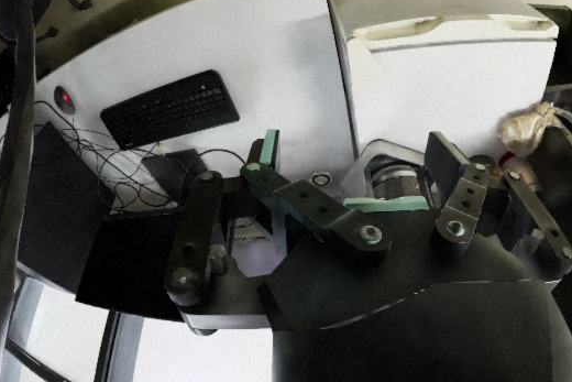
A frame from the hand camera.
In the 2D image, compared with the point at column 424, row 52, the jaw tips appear lower.
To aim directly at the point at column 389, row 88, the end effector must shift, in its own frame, down.
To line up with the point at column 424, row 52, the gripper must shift right.
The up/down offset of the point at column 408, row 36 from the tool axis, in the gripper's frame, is 1.1 in up.
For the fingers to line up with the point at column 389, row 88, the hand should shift 5.8 in right.
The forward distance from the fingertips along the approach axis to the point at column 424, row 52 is 14.1 in.
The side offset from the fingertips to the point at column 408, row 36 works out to 6.4 in right.
